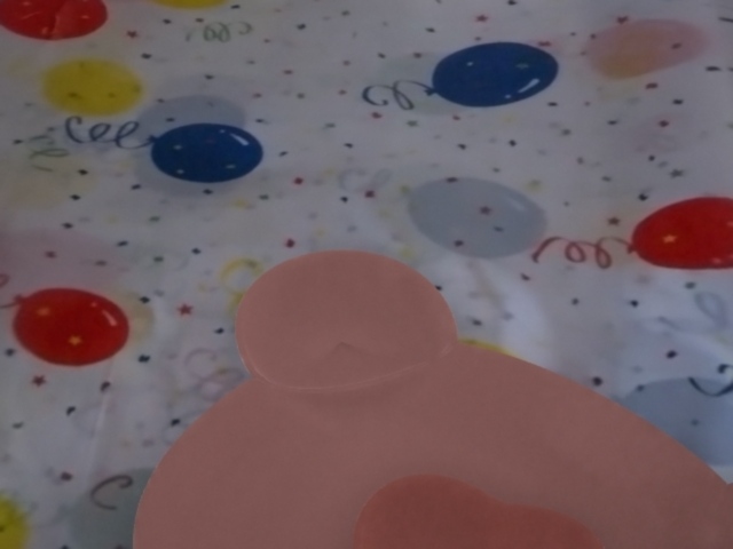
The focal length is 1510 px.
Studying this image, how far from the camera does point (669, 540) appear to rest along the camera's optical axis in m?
0.457

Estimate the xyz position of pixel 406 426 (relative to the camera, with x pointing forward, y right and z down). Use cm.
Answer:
(49.0, 1.3, 4.9)

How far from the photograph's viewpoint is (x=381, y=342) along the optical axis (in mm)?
511

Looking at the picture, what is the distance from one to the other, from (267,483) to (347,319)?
72mm

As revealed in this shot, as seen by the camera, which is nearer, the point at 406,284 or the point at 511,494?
the point at 511,494

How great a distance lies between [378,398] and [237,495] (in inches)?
2.32

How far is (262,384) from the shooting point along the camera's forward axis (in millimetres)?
477

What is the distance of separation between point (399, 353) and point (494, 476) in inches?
2.13

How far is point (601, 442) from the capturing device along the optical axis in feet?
1.546

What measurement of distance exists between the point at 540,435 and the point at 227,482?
10.0 cm

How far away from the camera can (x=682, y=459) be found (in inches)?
17.98

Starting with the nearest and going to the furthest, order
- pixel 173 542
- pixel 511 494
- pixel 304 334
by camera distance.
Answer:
pixel 173 542
pixel 511 494
pixel 304 334

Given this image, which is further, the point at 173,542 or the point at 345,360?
the point at 345,360

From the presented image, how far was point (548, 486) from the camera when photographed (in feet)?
1.564

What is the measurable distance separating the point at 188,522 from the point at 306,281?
0.337 feet

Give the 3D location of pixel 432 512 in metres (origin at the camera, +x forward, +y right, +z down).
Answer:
(0.464, 0.020, 0.073)

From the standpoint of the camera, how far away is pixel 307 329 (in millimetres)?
515

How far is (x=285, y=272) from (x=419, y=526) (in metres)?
0.103

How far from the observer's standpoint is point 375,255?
1.694 ft

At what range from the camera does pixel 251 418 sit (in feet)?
1.557

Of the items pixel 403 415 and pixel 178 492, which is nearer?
pixel 178 492

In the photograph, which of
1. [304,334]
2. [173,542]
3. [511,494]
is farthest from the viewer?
[304,334]

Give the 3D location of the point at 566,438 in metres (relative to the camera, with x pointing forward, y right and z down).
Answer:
(0.477, 0.063, 0.052)
